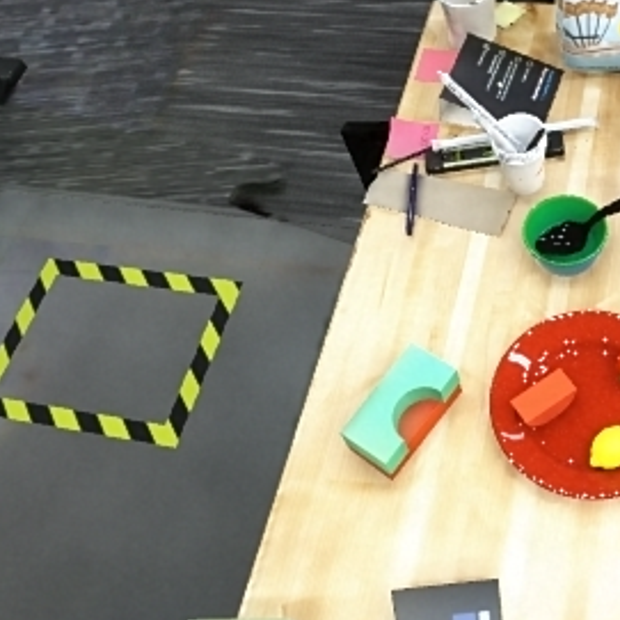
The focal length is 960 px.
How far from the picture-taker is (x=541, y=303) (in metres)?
1.323

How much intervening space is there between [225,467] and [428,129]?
1190 mm

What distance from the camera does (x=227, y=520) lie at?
7.783ft

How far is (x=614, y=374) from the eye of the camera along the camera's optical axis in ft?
4.055

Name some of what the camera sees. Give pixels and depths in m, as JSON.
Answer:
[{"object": "black spoon", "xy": [559, 236], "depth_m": 1.343}]

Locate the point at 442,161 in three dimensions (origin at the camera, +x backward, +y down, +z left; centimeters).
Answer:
(-148.0, -23.3, -20.8)

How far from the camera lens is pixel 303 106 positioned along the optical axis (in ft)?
9.890

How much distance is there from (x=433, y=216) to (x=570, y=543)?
0.524 m

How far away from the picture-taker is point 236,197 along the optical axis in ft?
9.469

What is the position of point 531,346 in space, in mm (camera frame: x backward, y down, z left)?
(-1271, 49, -297)

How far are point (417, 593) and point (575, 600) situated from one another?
0.597 feet

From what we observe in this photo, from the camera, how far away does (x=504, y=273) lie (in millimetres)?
1363

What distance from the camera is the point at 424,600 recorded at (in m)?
1.134

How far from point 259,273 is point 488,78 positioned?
1.311m

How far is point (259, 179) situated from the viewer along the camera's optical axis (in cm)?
290.1
